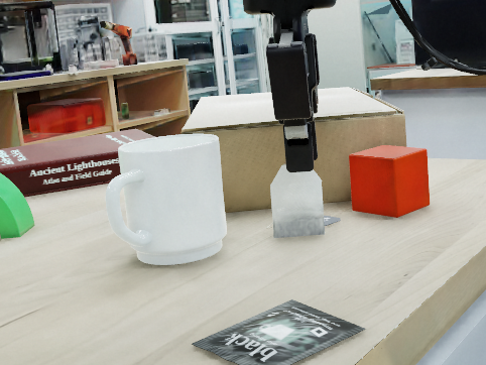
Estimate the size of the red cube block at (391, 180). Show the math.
True span ≈ 6.9 cm
Opposite edges: (350, 183), (428, 179)
Span in pixels = sqrt((428 - 350)^2 + (183 - 179)^2) = 78 px
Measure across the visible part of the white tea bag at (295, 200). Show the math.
True span ≈ 4.2 cm
Opposite edges: (271, 202), (322, 198)
Span in pixels = sqrt((322 - 271)^2 + (202 - 198)^2) = 51 px
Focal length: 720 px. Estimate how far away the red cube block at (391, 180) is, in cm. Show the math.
Depth = focal length * true span / span in pixels = 720 * 6.9 / 78 = 63.7 cm
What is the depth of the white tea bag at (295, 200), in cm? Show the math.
Depth = focal length * true span / span in pixels = 720 * 4.2 / 51 = 59.3 cm
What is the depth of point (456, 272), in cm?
47.6
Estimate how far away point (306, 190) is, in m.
0.589
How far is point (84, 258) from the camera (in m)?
0.583
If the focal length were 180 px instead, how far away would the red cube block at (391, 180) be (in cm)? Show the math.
Depth = focal length * true span / span in pixels = 180 * 6.9 / 78 = 15.9 cm
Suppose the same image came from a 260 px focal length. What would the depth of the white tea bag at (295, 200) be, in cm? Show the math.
Depth = focal length * true span / span in pixels = 260 * 4.2 / 51 = 21.4 cm
